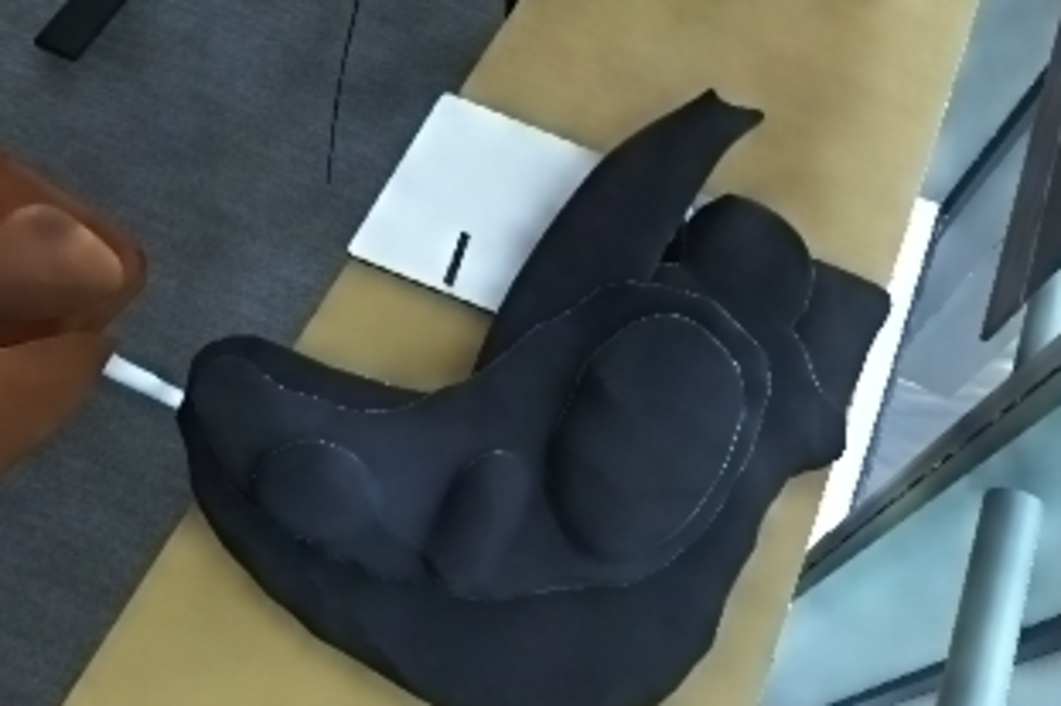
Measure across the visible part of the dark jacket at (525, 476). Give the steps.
Actual span ≈ 59.1 cm
Endpoints: (277, 602), (887, 293)
Apparent span = sqrt((887 - 277)^2 + (602 - 293)^2) = 684 px
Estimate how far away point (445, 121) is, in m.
0.954
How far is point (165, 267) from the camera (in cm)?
165.7
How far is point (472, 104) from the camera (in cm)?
96.8
